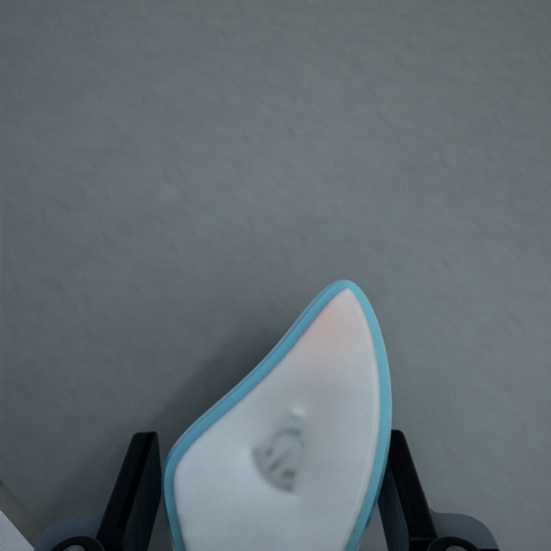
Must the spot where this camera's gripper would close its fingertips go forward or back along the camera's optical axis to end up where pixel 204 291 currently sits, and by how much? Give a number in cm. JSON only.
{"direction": "forward", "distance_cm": 6.2}

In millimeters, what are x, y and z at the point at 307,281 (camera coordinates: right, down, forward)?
(13, 2, 221)

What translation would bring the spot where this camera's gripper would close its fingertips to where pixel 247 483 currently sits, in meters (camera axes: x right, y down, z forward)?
(-0.004, -0.001, -0.032)

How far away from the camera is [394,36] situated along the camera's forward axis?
0.257 meters

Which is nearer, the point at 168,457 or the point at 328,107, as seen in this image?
the point at 168,457

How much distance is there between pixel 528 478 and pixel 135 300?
16.0 cm

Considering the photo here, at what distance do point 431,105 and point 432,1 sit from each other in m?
0.057

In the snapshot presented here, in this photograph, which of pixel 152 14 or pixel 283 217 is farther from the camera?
pixel 152 14

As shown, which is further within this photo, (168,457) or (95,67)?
(95,67)

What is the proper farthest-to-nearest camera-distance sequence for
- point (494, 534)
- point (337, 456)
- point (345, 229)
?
point (345, 229)
point (494, 534)
point (337, 456)

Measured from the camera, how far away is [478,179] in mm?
234

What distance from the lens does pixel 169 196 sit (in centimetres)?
23.3

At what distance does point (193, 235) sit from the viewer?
0.747 feet

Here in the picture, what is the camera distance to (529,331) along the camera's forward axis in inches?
8.45

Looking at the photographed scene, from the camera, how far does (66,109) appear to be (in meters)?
0.246

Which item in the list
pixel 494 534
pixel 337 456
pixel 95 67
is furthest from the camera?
pixel 95 67

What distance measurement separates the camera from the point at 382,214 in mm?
230

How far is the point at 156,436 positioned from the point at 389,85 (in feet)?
0.599

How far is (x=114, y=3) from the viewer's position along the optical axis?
264 millimetres

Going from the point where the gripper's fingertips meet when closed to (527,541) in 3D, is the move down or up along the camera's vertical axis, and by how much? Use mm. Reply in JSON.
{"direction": "down", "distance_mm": 44}

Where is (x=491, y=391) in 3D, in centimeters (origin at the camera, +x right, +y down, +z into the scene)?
(8.1, 4.3, 20.8)

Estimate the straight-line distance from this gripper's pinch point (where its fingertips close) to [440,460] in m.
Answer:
0.077

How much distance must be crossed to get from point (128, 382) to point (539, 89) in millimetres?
217

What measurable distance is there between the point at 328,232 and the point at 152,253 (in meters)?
0.072

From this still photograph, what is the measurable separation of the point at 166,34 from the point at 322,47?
0.073m

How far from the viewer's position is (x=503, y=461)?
0.657 feet

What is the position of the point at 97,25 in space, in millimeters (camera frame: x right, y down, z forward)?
(-83, -117, 260)
